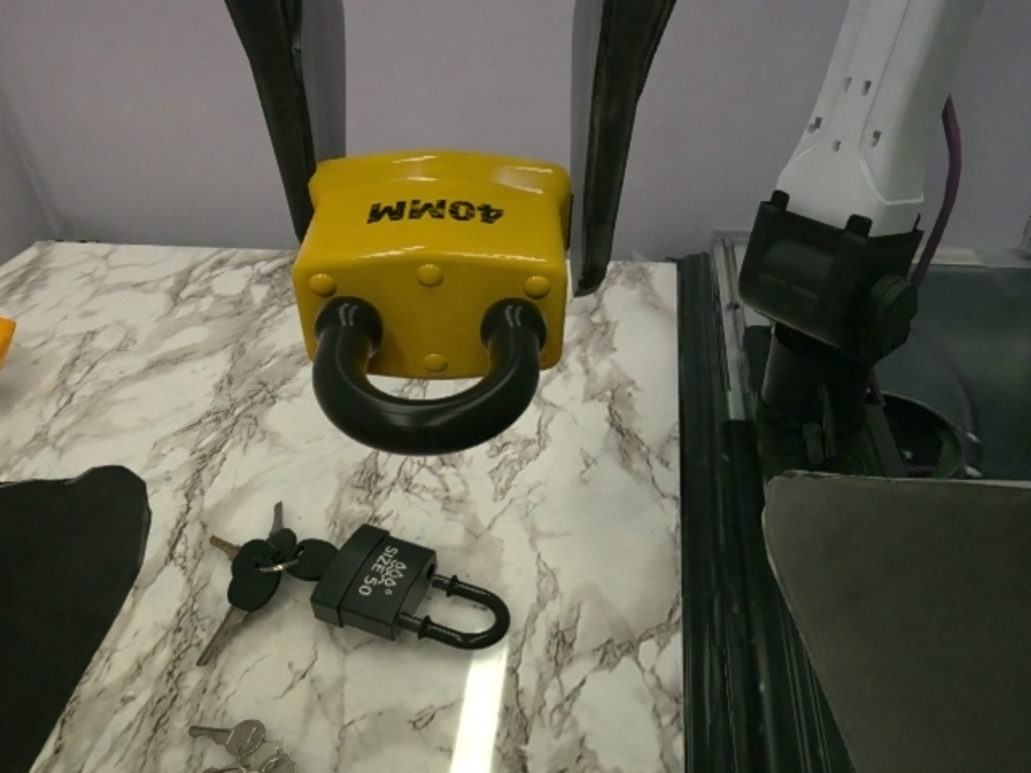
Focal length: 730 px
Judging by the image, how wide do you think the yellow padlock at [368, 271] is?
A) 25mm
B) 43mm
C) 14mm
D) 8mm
B
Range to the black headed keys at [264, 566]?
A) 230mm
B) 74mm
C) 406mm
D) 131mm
C
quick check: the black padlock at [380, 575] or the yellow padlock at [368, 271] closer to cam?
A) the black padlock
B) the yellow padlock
B
